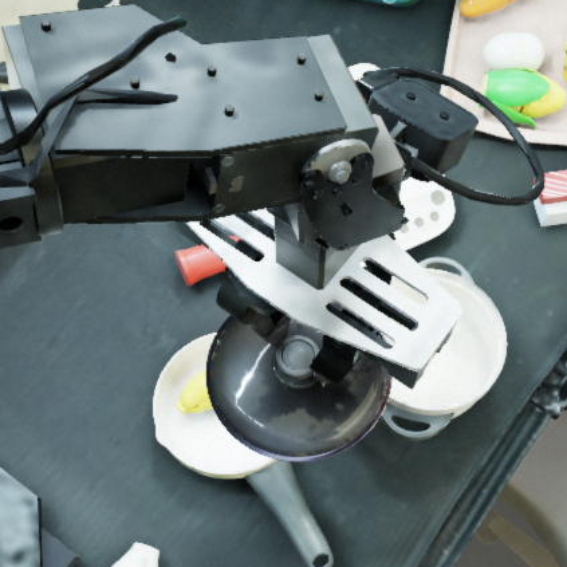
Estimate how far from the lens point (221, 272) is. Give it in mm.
732 mm

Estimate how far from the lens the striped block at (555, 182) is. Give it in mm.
728 mm

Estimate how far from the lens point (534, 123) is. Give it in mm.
778 mm

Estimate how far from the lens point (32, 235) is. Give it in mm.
280 mm

